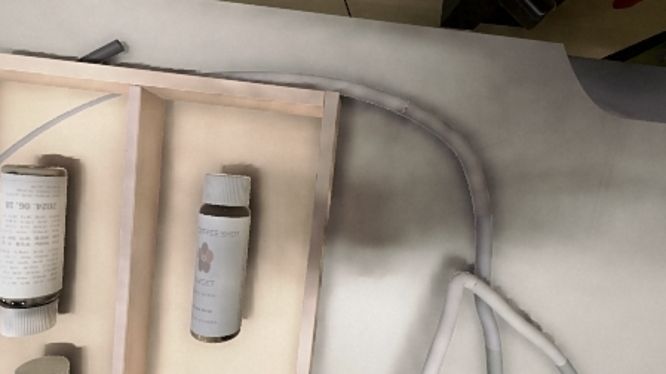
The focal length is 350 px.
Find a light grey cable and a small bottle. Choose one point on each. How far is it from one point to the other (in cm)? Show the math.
Light grey cable: at (484, 205), depth: about 18.0 cm
Small bottle: at (21, 299), depth: about 15.6 cm
Offset in the image plane: about 22.3 cm
Depth offset = 18.0 - 15.6 = 2.4 cm
Straight-line distance = sqrt(offset in the image plane^2 + depth offset^2) = sqrt(22.3^2 + 2.4^2) = 22.4 cm
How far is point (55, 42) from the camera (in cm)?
18.1
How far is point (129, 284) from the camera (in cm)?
15.8
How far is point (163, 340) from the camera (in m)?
0.184
